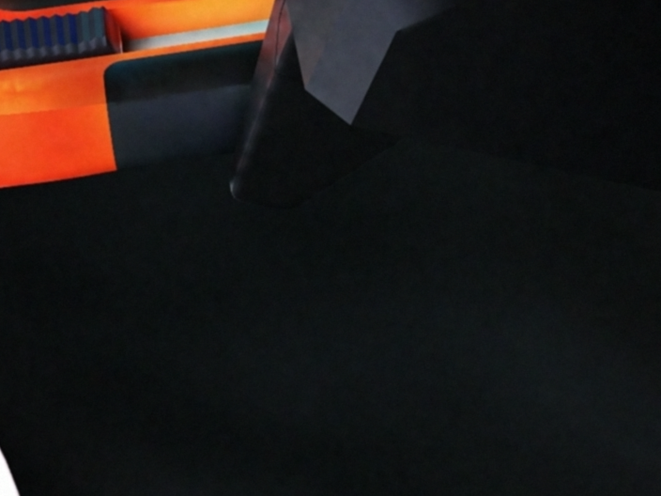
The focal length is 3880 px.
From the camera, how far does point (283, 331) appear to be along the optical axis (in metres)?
0.690

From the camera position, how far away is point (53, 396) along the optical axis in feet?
2.224

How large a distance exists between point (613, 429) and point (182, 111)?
0.392 ft

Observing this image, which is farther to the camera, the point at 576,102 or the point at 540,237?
the point at 540,237

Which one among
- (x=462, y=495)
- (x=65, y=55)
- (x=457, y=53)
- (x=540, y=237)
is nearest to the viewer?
(x=457, y=53)

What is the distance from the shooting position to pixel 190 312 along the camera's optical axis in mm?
693

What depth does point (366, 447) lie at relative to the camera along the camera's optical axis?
2.203 feet

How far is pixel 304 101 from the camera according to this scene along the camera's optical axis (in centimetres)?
58.0

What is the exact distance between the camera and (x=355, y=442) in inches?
26.47

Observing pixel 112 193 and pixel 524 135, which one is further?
pixel 112 193

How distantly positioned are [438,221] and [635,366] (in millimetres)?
49

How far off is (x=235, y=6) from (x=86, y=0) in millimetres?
23

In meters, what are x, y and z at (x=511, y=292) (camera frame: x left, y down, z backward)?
(-0.033, 0.008, -0.697)

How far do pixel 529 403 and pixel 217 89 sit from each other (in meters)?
0.111

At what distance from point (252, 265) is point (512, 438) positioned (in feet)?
0.202

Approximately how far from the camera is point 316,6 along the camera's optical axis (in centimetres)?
50.2

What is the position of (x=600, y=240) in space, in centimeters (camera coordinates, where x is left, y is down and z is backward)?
(-4.9, -0.1, -70.6)

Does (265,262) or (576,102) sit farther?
(265,262)

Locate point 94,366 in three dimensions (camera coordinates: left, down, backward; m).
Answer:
(0.042, 0.021, -0.683)

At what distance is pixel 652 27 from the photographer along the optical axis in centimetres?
49.7

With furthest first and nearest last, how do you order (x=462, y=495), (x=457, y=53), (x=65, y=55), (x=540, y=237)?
(x=540, y=237)
(x=462, y=495)
(x=65, y=55)
(x=457, y=53)

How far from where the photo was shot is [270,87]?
1.895 ft
